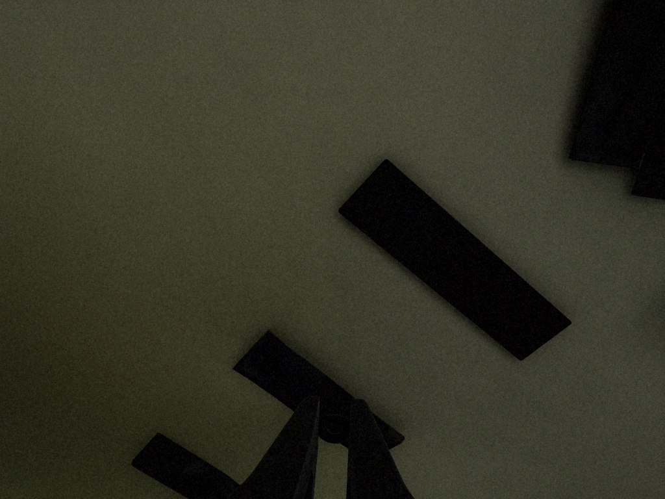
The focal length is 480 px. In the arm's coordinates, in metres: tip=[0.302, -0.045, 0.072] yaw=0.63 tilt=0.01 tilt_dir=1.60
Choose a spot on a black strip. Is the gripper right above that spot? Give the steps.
Black strip: at (386, 201)
Spot straight below the gripper: (336, 385)
Offset right in the picture: about 0.008 m
Offset up in the picture: about 0.049 m
Picture right, in the arm's axes = (cos(yaw), sin(yaw)) = (cos(0.63), sin(0.63)) = (0.808, 0.589)
Picture up, in the arm's axes = (-sin(yaw), cos(yaw)) = (-0.589, 0.808)
Move = offset right * picture right + offset up * picture up = 0.008 * (0.808, 0.589) + 0.049 * (-0.589, 0.808) = (-0.022, 0.044) m
Goal = tip + move = (0.302, -0.045) + (-0.022, 0.044) = (0.280, -0.001) m
Distance to move = sqrt((-0.022)^2 + 0.044^2) = 0.049 m
Lined up (within 0.02 m)? 0.049 >= 0.02, so no
